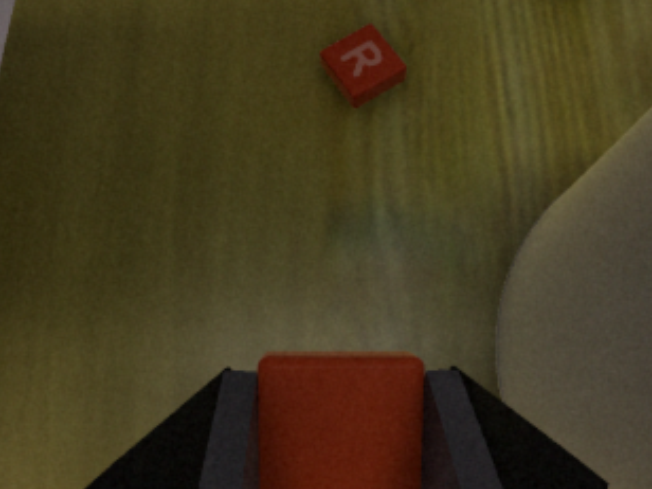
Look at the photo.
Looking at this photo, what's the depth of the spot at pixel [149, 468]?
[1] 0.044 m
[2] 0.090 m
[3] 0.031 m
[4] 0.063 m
2
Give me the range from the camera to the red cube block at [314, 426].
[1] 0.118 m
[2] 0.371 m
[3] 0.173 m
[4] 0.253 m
1
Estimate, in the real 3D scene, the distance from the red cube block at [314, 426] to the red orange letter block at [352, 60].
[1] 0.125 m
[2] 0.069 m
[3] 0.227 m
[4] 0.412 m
3
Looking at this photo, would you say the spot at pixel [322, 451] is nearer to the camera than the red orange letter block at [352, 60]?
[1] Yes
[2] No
1
